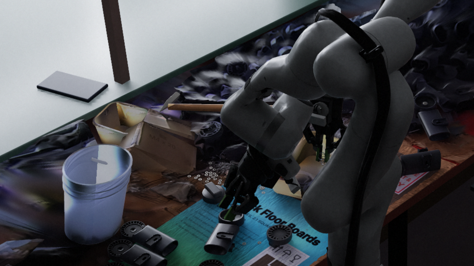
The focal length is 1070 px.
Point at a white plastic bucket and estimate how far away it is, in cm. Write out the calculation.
Pixel: (103, 180)
Opposite edges: (97, 144), (97, 243)
Size in pixels = 243 - 144 = 99 px
Physical size ≈ 25.2 cm
Depth = focal length × physical size / size in pixels = 1070 × 25.2 / 99 = 272.4 cm
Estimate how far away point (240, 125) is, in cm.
233.7
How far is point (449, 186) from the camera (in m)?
3.877
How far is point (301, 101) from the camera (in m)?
2.383
